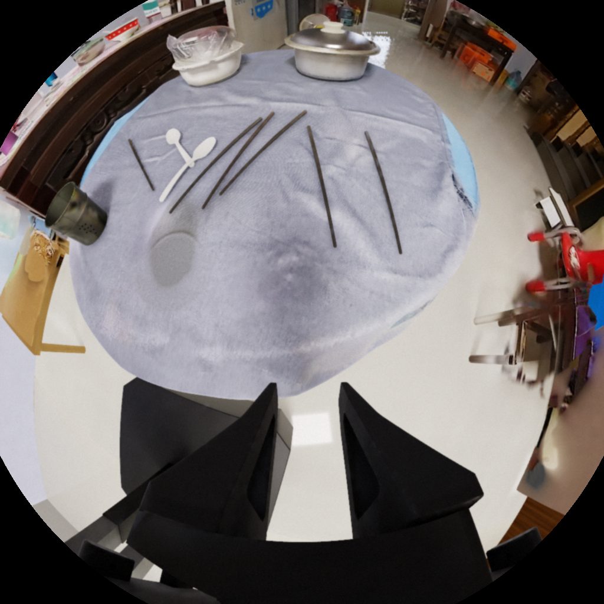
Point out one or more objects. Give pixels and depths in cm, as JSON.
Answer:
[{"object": "cooking pot", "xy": [325, 67], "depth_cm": 33.6}, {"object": "white bowl", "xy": [228, 67], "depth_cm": 35.0}, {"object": "pot lid", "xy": [344, 43], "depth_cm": 26.6}, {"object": "white plastic spoon", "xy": [203, 152], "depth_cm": 32.9}]

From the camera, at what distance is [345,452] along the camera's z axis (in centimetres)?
8.5

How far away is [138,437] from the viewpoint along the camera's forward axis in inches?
22.62

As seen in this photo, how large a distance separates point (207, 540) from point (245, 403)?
0.818m

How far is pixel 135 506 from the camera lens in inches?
11.93

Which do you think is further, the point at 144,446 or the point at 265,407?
the point at 144,446

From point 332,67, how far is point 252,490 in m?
0.664

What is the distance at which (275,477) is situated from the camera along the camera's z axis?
563 mm

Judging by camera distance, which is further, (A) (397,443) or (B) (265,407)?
(B) (265,407)

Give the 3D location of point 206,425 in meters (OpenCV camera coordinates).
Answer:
(-0.286, 0.371, 0.593)

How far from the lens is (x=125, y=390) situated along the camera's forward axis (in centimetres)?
60.6

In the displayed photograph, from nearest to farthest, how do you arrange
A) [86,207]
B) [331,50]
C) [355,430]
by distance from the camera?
[355,430] → [86,207] → [331,50]

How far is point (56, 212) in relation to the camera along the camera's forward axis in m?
0.229

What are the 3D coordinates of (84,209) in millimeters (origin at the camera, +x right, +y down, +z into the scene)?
(-359, -153, 242)

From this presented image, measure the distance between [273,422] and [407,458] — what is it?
0.205ft

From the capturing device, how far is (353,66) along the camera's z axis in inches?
12.95

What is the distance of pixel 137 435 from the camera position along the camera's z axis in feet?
1.892

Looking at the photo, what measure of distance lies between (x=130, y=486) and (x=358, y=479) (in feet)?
3.474
